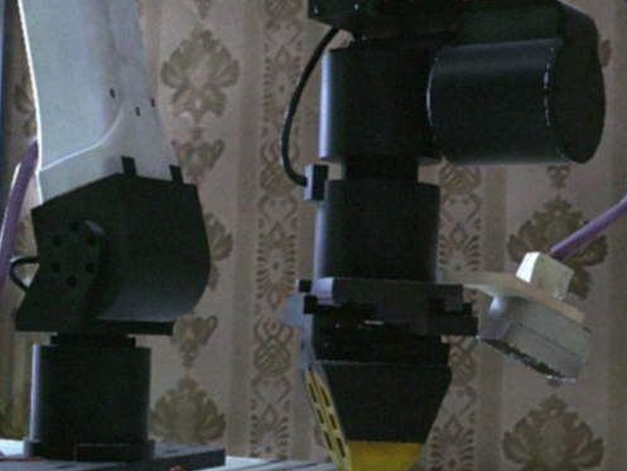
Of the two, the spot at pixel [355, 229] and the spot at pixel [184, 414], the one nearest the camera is the spot at pixel [355, 229].
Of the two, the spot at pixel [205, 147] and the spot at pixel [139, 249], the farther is the spot at pixel [205, 147].
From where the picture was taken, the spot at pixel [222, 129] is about 109.5 centimeters away.
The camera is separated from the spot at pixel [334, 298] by 60.0 centimeters.
